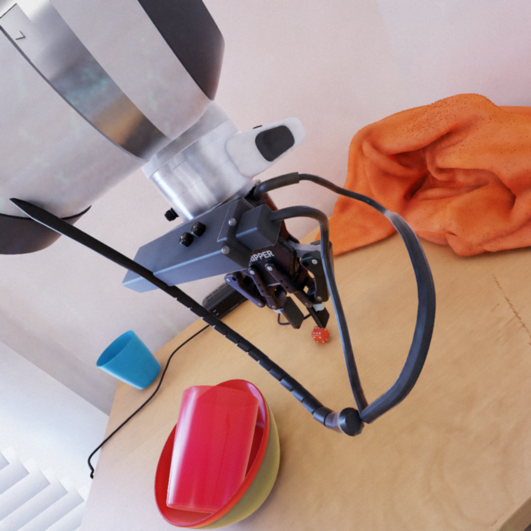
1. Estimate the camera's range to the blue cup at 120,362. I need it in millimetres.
447
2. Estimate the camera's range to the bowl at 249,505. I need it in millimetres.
208
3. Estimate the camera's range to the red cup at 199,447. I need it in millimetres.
216
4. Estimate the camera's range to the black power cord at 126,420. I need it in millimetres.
434
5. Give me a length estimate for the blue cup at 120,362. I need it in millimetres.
106
